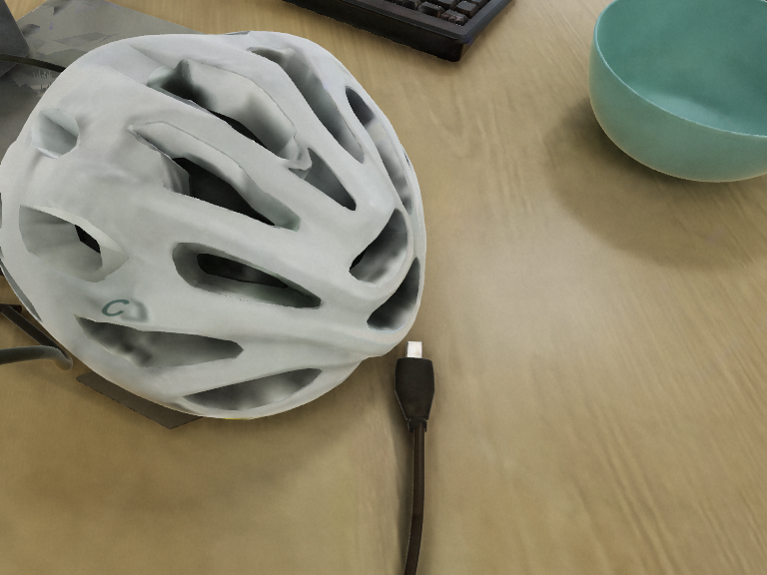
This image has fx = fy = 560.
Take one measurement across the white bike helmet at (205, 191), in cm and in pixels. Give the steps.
Physical span ≈ 18.4 cm
Opposite edges: (186, 33), (234, 419)
Apparent span = √((234 - 186)² + (419 - 33)²) = 389 px
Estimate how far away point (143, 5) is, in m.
0.507
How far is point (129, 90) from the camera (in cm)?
24.2
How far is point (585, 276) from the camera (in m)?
0.357
